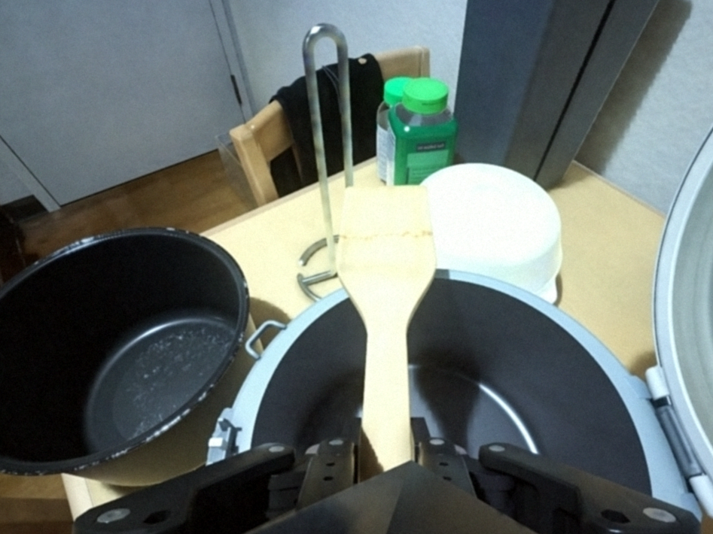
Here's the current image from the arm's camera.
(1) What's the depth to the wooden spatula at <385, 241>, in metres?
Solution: 0.234
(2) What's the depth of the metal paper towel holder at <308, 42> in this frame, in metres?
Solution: 0.326
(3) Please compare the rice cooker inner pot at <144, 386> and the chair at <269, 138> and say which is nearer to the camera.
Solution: rice cooker inner pot
